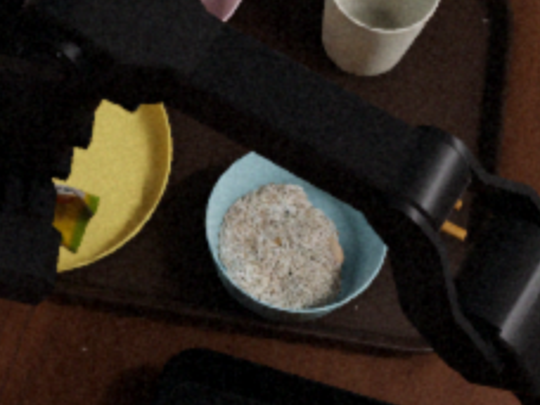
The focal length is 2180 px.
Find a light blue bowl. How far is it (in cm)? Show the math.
Location: (249, 174)
Edges: (207, 206), (359, 291)
Span in the image = sqrt((359 - 207)^2 + (291 - 206)^2) = 174 px
True span ≈ 11.4 cm
Distance from the camera = focal length * true span / span in the image = 2180 * 11.4 / 174 = 142.8 cm
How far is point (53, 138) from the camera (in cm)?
117.0
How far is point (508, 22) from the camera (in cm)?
151.0
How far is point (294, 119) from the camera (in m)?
1.043
